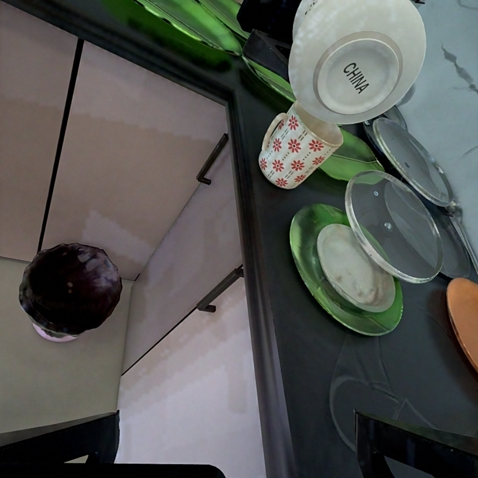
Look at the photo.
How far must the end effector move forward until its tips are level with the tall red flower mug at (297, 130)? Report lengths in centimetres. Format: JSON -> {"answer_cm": 27.6}
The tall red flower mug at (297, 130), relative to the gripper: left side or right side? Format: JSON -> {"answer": "right"}
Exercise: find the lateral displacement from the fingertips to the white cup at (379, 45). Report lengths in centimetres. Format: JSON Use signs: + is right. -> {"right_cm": 7.2}
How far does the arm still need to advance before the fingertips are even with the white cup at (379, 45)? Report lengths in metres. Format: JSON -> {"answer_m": 0.033}
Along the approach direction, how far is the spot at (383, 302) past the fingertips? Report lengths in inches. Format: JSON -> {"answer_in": 11.6}
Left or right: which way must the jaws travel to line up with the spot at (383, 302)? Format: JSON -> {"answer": "right"}
